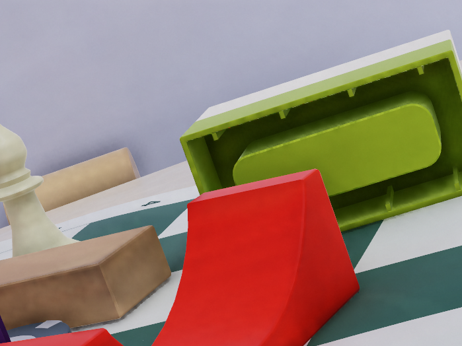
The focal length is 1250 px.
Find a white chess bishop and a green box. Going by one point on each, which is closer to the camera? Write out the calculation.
White chess bishop: pixel (2, 164), depth: about 31.5 cm
Green box: pixel (405, 103), depth: about 27.5 cm
Comparison: 27.5 < 31.5
Closer: green box
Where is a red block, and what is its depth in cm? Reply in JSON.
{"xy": [240, 304], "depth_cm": 22.1}
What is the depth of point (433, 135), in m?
0.28
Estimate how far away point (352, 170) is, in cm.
27.8
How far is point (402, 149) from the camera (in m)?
0.28
